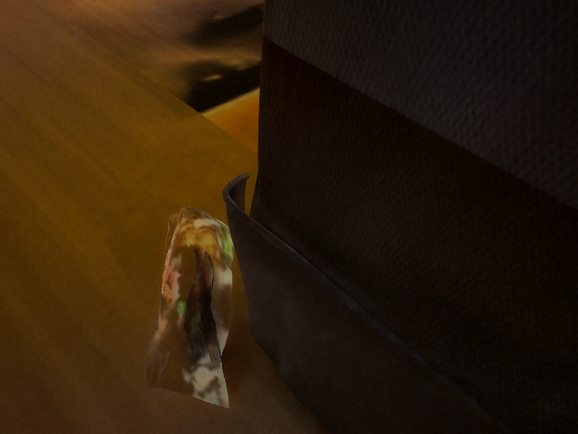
[request] How much distance separates the camera from the plastic bag near column 195, row 291?
[reply] Approximately 44.3 centimetres.
[request] What's the length of the vector from the plastic bag near column 195, row 291 to the spot at column 575, row 14?
[reply] 38.1 centimetres or so.
[request] What is the depth value of the spot at column 351, row 300?
[reply] Depth: 26.1 centimetres.
[request] Need depth of the spot at column 541, row 168 from the camera.
[reply] Around 14.8 centimetres.
[request] Find the depth of the spot at column 575, row 14.
[reply] About 11.9 centimetres from the camera.
[request] Quick check: how far is the spot at column 186, row 140 from the spot at column 358, row 103?
[reply] Best guess: 52.9 centimetres.
